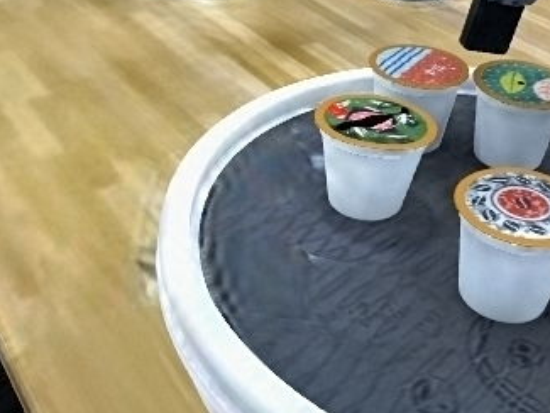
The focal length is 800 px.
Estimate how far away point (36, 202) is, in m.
0.68
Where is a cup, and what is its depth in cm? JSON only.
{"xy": [513, 280], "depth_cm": 29.2}
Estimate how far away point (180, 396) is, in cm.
50.7
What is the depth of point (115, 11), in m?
1.05
